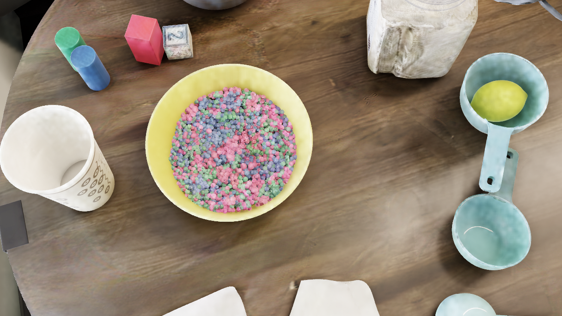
Report the depth value at the medium measuring cup @ (492, 227). Measure in centimeters. Digits only.
Answer: 66.1
Q: distance between the blue cylinder block @ (93, 67) and the medium measuring cup @ (492, 227), in centimeters? Digits only.
Answer: 47.6
what depth is the blue cylinder block @ (93, 67) at
Measure in centimeters. Digits only.
Answer: 67.8
the depth at the patterned paper cup @ (58, 141), in centimeters? Digits only.
Answer: 64.3
Does the gap between the lens and the yellow bowl @ (187, 90) exceed 100 centimeters?
Answer: no
What's the camera depth reading for the small multicoloured balls @ (261, 125), in centimeters? Digits only.
Answer: 67.1
What's the z-distance of the number block @ (179, 35) from the camera, in centimeters? Digits only.
Answer: 71.5
